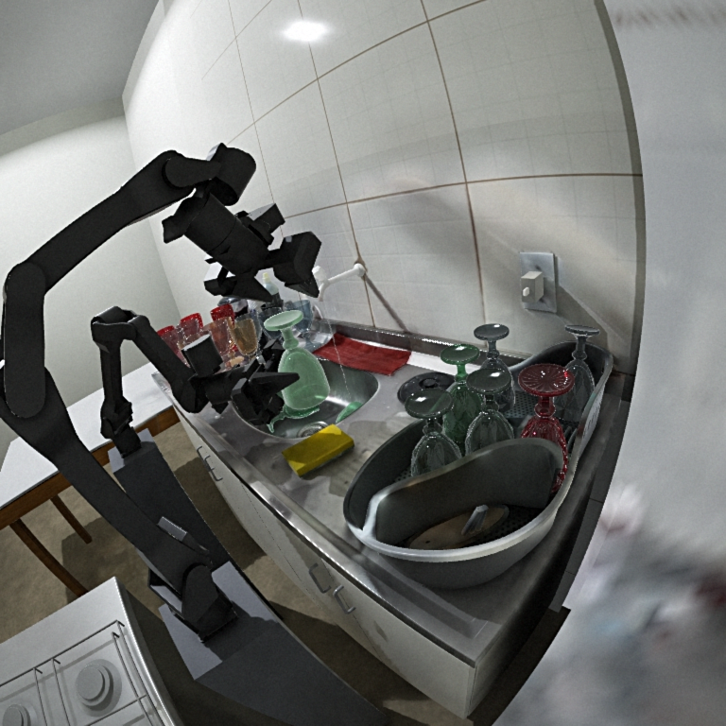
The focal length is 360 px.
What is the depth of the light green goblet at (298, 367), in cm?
60.4
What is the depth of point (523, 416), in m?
0.610
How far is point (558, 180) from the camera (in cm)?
49.5
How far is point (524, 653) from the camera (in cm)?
87.4
